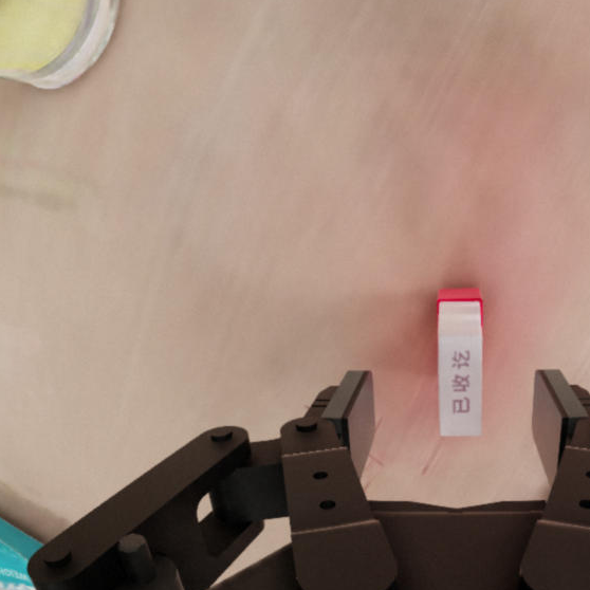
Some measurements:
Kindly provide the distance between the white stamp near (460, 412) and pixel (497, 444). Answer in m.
0.082 m
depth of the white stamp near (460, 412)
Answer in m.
0.151 m
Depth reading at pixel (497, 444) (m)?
0.215 m
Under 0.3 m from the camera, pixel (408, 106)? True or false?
True
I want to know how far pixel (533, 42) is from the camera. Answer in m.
0.178 m
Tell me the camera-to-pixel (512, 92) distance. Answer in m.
0.185 m
